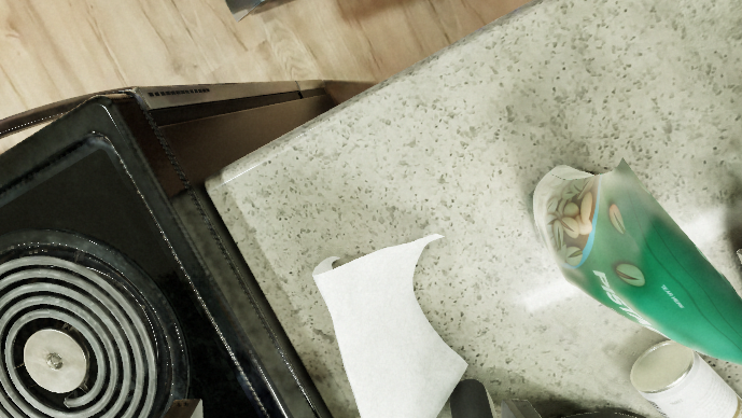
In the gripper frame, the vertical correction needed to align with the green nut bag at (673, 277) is 22 millimetres up.
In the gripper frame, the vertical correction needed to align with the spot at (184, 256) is 10 millimetres up.
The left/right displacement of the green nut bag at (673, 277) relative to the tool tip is 171 millimetres right.
